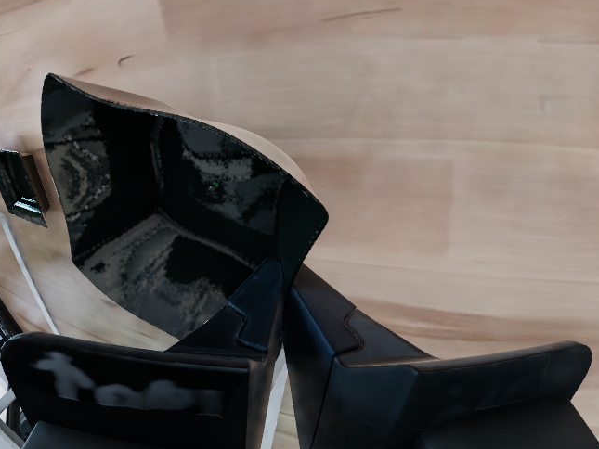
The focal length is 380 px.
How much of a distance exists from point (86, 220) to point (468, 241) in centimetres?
14.7

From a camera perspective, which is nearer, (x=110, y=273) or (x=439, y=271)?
(x=110, y=273)

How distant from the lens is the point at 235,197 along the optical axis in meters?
0.123

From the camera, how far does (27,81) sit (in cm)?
17.9

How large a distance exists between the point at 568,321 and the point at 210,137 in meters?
0.177

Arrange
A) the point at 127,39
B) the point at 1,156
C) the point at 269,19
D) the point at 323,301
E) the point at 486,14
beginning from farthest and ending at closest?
the point at 1,156
the point at 127,39
the point at 269,19
the point at 486,14
the point at 323,301

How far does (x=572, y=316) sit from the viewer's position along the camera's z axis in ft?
0.470

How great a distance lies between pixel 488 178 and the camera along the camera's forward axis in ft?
0.416

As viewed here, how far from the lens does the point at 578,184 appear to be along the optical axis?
0.114m

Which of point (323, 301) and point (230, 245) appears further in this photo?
point (230, 245)

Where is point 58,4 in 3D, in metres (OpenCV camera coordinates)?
(-0.120, -0.113, 0.141)

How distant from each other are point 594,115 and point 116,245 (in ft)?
0.606

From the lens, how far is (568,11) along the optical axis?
8.5 centimetres

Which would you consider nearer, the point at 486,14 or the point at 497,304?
the point at 486,14

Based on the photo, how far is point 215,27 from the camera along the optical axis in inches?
5.04

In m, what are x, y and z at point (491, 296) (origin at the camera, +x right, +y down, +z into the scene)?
(0.087, 0.033, 0.154)

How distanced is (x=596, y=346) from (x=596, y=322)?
0.063 feet

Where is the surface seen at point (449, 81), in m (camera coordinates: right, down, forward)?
(0.052, -0.046, 0.113)

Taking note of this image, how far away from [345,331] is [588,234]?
124 mm

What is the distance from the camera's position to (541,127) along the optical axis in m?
0.109

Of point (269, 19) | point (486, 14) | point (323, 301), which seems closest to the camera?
point (323, 301)

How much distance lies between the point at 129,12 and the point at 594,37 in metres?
0.181

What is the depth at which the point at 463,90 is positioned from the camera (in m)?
0.113
